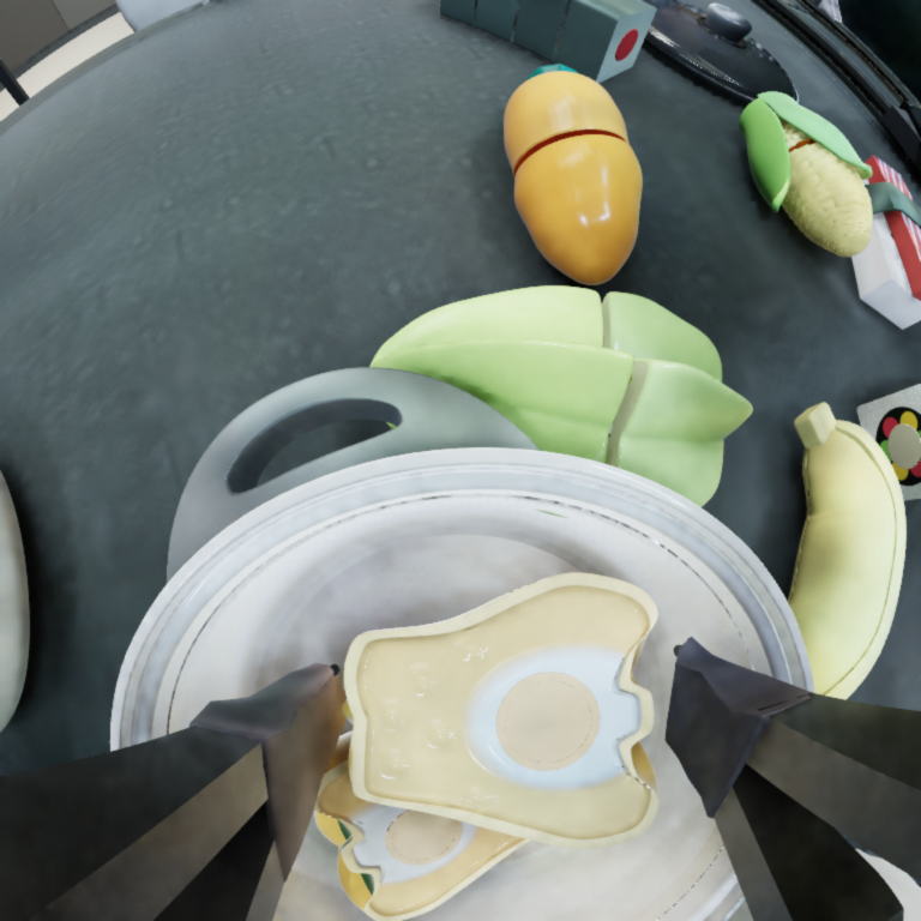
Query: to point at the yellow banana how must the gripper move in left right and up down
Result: 90 mm right / 6 mm up
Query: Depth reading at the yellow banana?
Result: about 86 mm
